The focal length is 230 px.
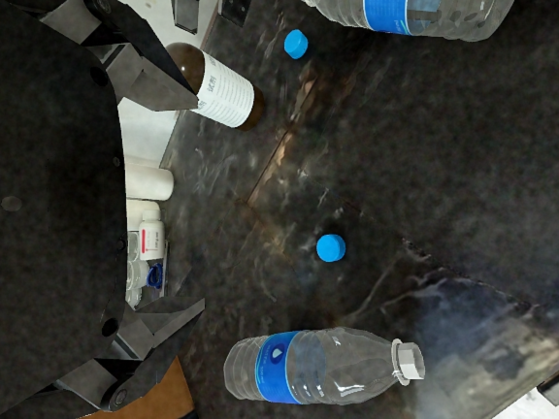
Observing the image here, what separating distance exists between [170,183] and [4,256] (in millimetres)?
509

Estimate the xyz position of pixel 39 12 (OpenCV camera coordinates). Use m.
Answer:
(-0.066, -0.057, 0.080)

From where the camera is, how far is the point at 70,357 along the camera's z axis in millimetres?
64

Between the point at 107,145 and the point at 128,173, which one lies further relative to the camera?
the point at 128,173

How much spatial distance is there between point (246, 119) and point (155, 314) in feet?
0.95

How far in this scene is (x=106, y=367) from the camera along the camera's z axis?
106 millimetres

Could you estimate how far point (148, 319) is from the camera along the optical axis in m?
0.12

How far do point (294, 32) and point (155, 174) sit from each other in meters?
0.37

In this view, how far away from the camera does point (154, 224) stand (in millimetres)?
529

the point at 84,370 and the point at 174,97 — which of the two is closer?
the point at 84,370

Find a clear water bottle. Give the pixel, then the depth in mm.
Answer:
[324, 364], 194 mm

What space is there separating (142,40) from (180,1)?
305 millimetres

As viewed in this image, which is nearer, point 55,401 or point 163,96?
point 55,401

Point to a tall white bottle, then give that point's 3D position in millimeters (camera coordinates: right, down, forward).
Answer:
[158,185], at (-227, -48, 518)

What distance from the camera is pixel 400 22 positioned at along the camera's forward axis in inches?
7.41

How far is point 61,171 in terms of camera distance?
2.49 inches

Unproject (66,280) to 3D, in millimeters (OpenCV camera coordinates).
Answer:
(-47, 16, 64)

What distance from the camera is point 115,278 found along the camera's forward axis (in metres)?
0.07

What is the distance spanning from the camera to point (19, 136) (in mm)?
57
